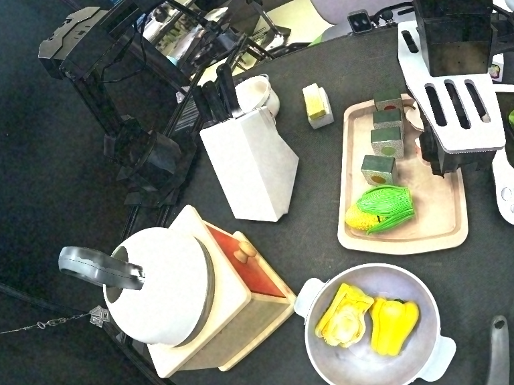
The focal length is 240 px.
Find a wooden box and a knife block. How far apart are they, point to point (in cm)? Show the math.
Wooden box: at (251, 286), depth ≈ 22.3 cm
Knife block: at (261, 190), depth ≈ 29.3 cm
Offset across the image ≈ 9.3 cm
Depth offset = 29.3 − 22.3 = 7.0 cm
Straight-line distance = √(offset across the image² + depth offset²) = √(9.3² + 7.0²) = 11.6 cm
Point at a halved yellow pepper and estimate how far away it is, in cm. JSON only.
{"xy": [344, 309], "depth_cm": 19.6}
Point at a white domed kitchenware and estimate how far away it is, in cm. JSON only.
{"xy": [179, 291], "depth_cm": 17.7}
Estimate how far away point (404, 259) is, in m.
0.217
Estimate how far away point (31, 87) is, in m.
0.403
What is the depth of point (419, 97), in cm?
12.3
